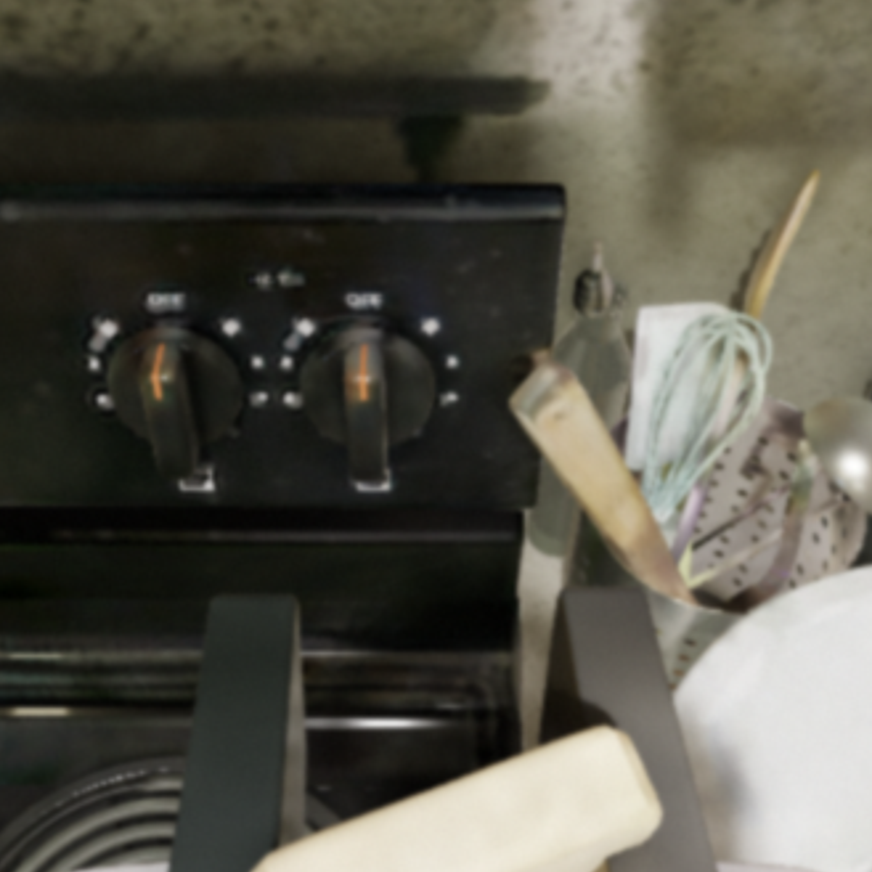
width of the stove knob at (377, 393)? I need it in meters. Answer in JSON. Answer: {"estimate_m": 0.050}
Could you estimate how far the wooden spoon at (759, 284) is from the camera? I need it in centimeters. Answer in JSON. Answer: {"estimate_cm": 52.0}
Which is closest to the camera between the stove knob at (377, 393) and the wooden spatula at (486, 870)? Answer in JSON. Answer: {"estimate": "wooden spatula"}
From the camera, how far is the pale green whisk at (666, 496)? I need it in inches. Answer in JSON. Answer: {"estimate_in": 22.7}
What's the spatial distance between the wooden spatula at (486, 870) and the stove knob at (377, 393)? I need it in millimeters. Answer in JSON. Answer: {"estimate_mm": 377}
